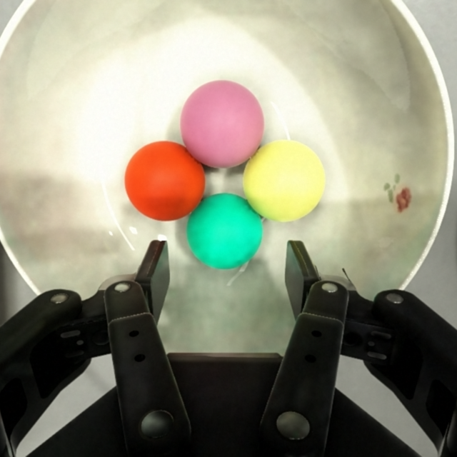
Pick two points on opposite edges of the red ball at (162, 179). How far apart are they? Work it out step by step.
Real size ≈ 3.8 cm
Edge pixels: (135, 152), (193, 210)
Apparent size = √((193 - 135)² + (210 - 152)²) = 82 px
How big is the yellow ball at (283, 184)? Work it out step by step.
Real size ≈ 3.8 cm
Edge pixels: (283, 139), (283, 222)
Apparent size = 222 - 139 = 83 px
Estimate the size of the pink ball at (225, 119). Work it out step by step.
Real size ≈ 3.8 cm
Edge pixels: (191, 154), (252, 93)
Apparent size = √((252 - 191)² + (154 - 93)²) = 86 px
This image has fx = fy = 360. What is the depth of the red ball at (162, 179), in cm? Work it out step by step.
Distance = focal length · real size / apparent size = 360 · 3.8 / 82 = 16.7 cm
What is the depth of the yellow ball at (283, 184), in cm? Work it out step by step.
Distance = focal length · real size / apparent size = 360 · 3.8 / 83 = 16.5 cm
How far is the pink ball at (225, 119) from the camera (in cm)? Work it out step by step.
Distance = focal length · real size / apparent size = 360 · 3.8 / 86 = 15.9 cm
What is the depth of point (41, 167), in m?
0.161
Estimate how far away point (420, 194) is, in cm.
14.8
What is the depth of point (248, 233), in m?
0.175
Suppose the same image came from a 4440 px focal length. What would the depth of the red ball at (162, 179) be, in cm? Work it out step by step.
Distance = focal length · real size / apparent size = 4440 · 3.8 / 82 = 205.8 cm
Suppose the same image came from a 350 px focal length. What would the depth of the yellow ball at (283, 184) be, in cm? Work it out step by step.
Distance = focal length · real size / apparent size = 350 · 3.8 / 83 = 16.0 cm
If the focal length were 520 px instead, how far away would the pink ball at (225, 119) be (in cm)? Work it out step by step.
Distance = focal length · real size / apparent size = 520 · 3.8 / 86 = 23.0 cm
